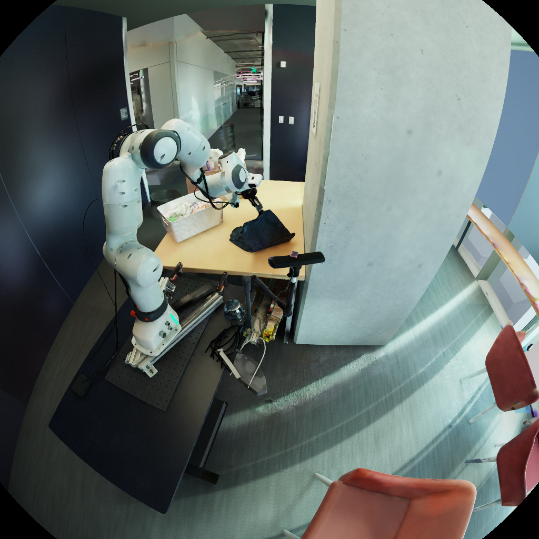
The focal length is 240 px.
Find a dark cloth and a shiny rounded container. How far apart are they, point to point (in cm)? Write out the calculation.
Dark cloth: at (256, 231), depth ≈ 120.0 cm
Shiny rounded container: at (232, 307), depth ≈ 94.1 cm
Offset across the image ≈ 35.7 cm
Depth offset = 120.0 − 94.1 = 25.9 cm
Straight-line distance = √(offset across the image² + depth offset²) = √(35.7² + 25.9²) = 44.1 cm
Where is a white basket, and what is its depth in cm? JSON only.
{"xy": [186, 226], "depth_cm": 137.5}
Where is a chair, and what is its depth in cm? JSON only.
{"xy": [508, 360], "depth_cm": 85.9}
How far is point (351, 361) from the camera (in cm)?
160.5
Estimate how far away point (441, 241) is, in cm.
98.2
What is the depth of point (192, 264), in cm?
126.3
